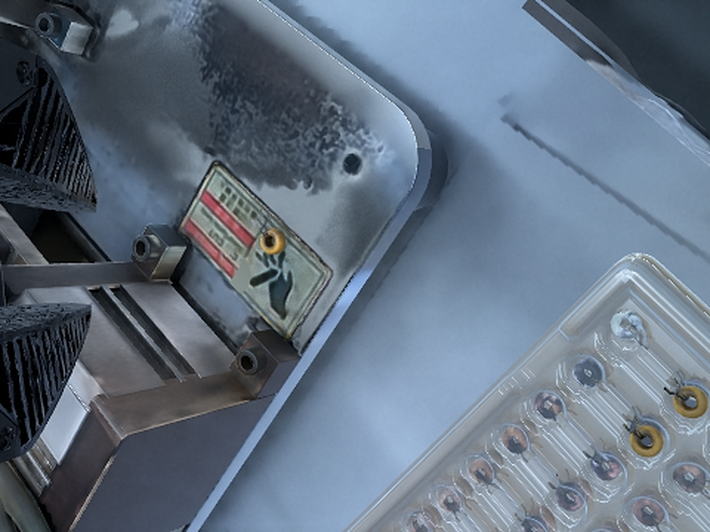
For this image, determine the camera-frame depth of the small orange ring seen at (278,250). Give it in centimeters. About 27.1 cm from the camera.
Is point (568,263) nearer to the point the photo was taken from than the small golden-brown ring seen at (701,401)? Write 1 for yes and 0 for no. 0
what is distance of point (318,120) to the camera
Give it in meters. That's 0.264 m.
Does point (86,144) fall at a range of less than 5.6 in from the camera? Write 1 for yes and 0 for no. 0
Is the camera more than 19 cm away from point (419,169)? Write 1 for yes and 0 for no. 1
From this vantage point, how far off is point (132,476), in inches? Looks like 9.3 in.
